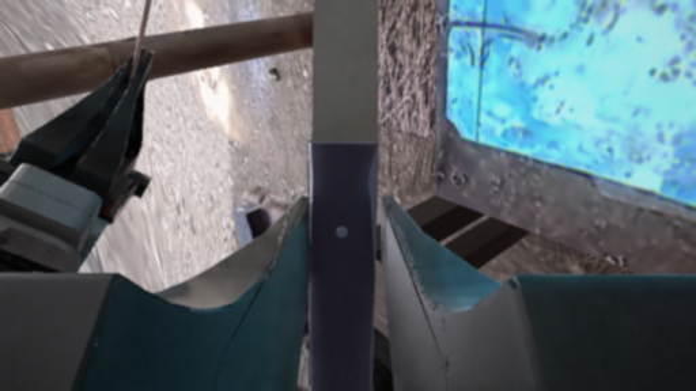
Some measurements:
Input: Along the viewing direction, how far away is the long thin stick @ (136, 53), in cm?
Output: About 33.7 cm
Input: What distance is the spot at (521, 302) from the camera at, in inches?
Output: About 1.4 in
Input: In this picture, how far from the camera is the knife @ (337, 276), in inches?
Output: About 5.7 in
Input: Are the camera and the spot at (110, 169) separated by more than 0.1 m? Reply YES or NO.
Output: YES
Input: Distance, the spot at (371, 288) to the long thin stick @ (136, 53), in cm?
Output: About 27.1 cm
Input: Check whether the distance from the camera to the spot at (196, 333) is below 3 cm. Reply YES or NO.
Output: NO
